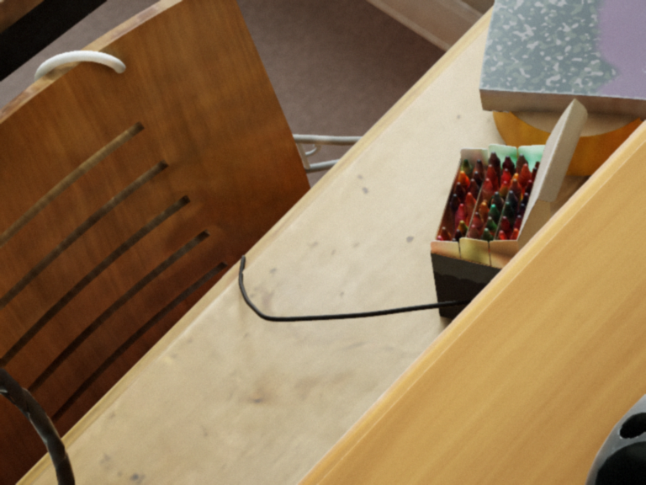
Order the spot at column 161, row 353 and the white coat hanger at column 319, row 167 by distance to the camera: which is closest? Going with the spot at column 161, row 353.
If I'm looking through this camera, how far away is the spot at column 505, row 39? Maybe 1.47 m.
camera to the spot at column 112, row 144 distance pls 1.59 m.
distance from camera to the spot at column 343, row 379? Looks like 1.44 m.
So how far away from us is the spot at column 161, row 80 in this picture? Approximately 1.57 m.
distance the spot at column 505, row 39 and the white coat hanger at column 319, row 167 Looks like 0.30 m.
Looking at this photo, is the spot at column 482, row 378 farther from the camera than the spot at column 178, row 158? No.
Estimate, in the real 3D scene, the distance from the spot at column 161, row 80 to the spot at column 161, row 353. ~0.21 m
